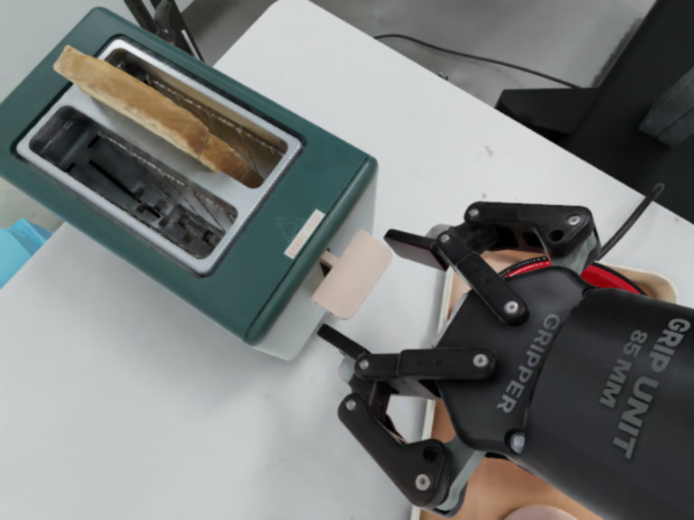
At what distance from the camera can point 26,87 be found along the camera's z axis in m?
0.26

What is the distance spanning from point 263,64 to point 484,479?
0.45 meters

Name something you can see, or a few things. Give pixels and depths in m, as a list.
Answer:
- bread slice [185,125]: 0.206 m

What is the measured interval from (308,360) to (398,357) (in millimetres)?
192

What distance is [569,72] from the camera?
105.0 cm

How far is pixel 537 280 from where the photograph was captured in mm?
178

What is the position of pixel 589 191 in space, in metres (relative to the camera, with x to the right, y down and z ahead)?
(0.231, -0.065, 0.401)

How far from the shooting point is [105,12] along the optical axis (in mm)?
270

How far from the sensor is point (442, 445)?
15.9 cm

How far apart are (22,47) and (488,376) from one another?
0.83m

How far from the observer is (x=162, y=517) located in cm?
33.8

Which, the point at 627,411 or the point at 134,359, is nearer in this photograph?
the point at 627,411

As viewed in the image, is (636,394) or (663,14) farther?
(663,14)

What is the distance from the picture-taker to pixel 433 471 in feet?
0.51

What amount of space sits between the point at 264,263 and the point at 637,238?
0.35 meters

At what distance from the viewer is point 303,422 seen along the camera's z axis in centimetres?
35.4

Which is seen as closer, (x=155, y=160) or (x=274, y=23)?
(x=155, y=160)

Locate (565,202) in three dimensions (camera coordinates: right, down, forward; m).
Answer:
(0.207, -0.054, 0.399)
